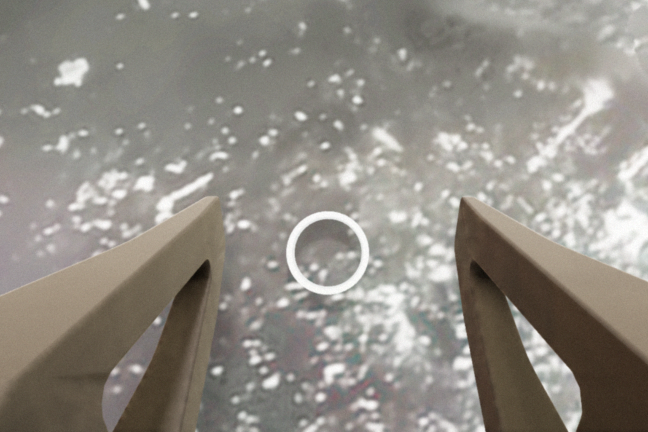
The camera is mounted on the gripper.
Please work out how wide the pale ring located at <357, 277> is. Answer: 0.8 inches.
